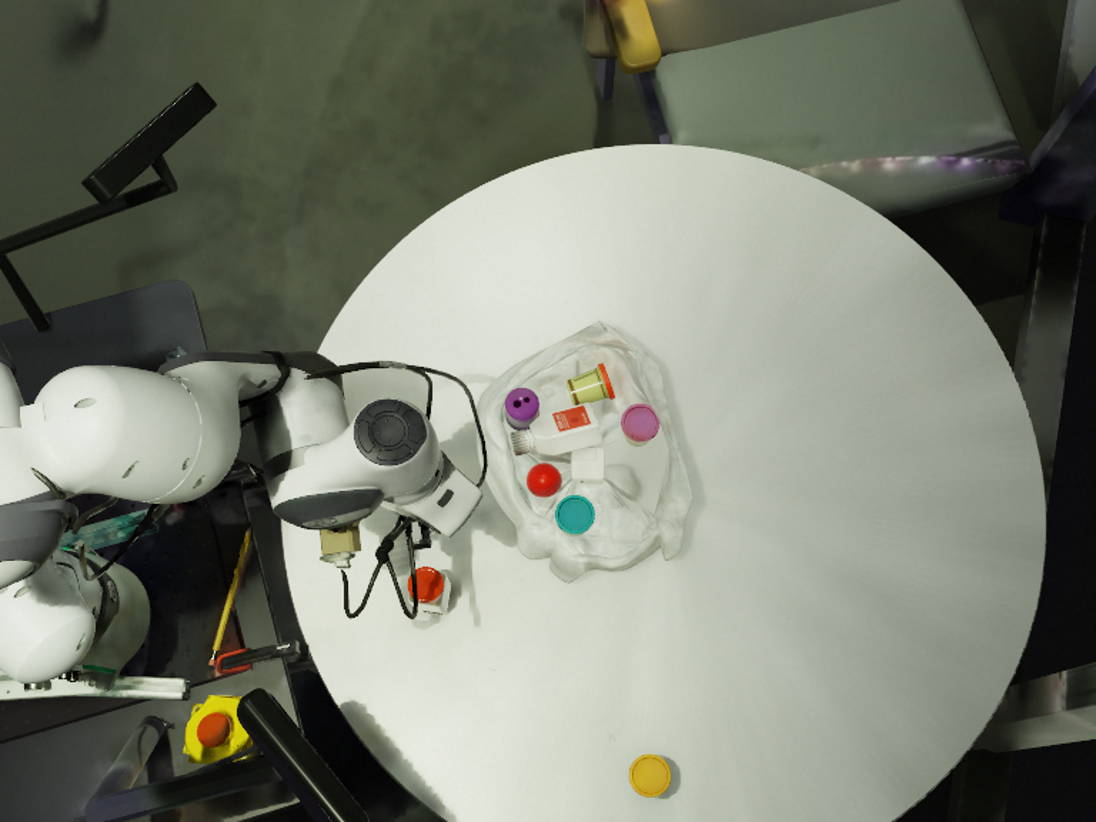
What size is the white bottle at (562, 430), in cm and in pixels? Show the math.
Real size: about 9.3 cm
Endpoints: (528, 439), (597, 422)
Apparent size = sqrt((597 - 528)^2 + (439 - 422)^2) = 71 px
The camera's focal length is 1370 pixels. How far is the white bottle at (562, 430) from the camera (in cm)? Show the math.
Depth = focal length * real size / apparent size = 1370 * 9.3 / 71 = 179.5 cm
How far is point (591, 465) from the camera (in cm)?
177.8
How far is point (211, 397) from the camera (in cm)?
118.8
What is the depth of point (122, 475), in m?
1.096
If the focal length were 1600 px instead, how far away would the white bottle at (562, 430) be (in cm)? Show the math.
Depth = focal length * real size / apparent size = 1600 * 9.3 / 71 = 209.6 cm
